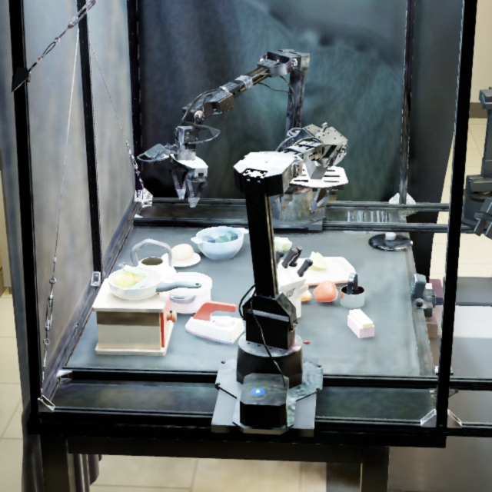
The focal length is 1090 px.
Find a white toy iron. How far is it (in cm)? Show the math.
Position in the image: (216, 326)
Edge pixels: (194, 315), (244, 327)
Span in pixels = √((244 - 194)² + (327 - 315)²) = 51 px
True span ≈ 11.1 cm
Distance = focal length · true span / span in pixels = 1090 · 11.1 / 51 = 237.2 cm
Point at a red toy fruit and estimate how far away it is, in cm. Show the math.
Position in the image: (326, 289)
Edge pixels: (317, 301), (334, 284)
Span in pixels = √((334 - 317)² + (301 - 284)²) = 24 px
True span ≈ 5.5 cm
Distance = focal length · true span / span in pixels = 1090 · 5.5 / 24 = 249.8 cm
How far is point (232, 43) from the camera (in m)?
2.97
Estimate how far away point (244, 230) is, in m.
2.78
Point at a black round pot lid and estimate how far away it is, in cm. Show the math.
Position in the image: (402, 242)
Edge pixels: (368, 241), (411, 241)
Span in pixels = 411 - 368 = 43 px
True span ≈ 11.2 cm
Distance = focal length · true span / span in pixels = 1090 · 11.2 / 43 = 283.9 cm
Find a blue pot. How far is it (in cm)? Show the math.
Position in the image: (231, 248)
Edge pixels: (195, 243), (242, 243)
Span in pixels = 242 - 195 = 47 px
True span ≈ 12.2 cm
Distance = focal length · true span / span in pixels = 1090 · 12.2 / 47 = 282.9 cm
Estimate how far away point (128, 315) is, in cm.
223.3
